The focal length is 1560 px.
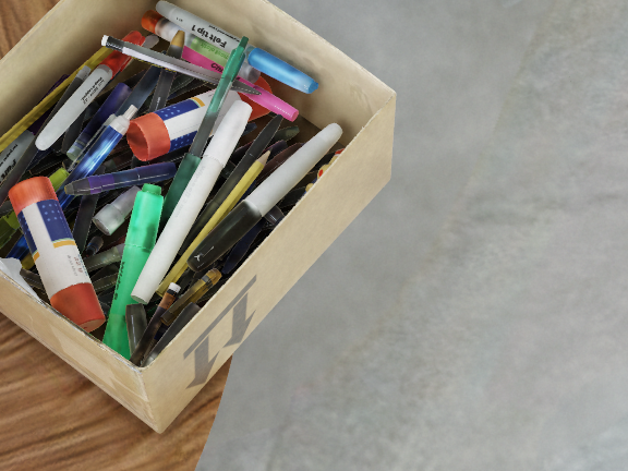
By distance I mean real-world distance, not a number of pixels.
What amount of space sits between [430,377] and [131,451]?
0.555 meters

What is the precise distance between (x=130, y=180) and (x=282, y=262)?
0.112 meters

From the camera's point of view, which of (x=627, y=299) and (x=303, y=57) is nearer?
(x=303, y=57)

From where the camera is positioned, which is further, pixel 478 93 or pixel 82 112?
pixel 478 93

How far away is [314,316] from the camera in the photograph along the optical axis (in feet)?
4.869

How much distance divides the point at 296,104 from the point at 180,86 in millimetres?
78

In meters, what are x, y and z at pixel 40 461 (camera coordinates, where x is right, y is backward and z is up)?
(-0.166, -0.950, -0.137)

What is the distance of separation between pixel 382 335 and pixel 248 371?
0.131 m

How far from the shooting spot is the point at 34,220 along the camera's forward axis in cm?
93.9

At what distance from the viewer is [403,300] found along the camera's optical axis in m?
1.491

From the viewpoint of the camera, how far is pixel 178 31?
1.007 metres

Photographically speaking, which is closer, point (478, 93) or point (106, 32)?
point (106, 32)

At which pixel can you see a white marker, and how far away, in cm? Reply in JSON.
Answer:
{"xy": [190, 210], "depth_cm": 95.3}

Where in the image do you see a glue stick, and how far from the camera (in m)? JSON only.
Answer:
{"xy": [47, 234], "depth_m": 0.936}

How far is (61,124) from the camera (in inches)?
37.15

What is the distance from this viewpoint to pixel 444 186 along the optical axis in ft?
5.072

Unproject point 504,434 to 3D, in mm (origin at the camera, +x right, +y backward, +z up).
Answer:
(177, -1444, -185)

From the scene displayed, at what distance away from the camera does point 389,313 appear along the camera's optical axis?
1486 millimetres

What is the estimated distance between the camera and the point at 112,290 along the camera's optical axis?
0.983 m
